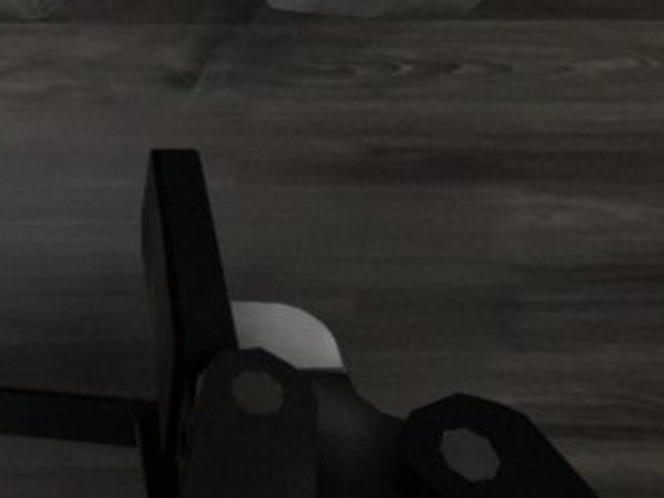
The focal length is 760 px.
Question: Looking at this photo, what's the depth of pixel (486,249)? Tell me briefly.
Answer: Pixel (486,249) is at a depth of 1.50 m.

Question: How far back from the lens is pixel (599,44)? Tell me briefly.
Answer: The distance between the lens and pixel (599,44) is 1.44 m.

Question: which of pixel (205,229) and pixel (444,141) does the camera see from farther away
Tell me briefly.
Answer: Of pixel (205,229) and pixel (444,141), the more distant from the viewpoint is pixel (444,141).

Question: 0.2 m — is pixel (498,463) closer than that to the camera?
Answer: yes

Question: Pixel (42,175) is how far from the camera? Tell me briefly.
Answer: Looking through the camera, pixel (42,175) is about 1.23 m away.

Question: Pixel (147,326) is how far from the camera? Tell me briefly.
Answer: The range from the camera to pixel (147,326) is 1.38 m.

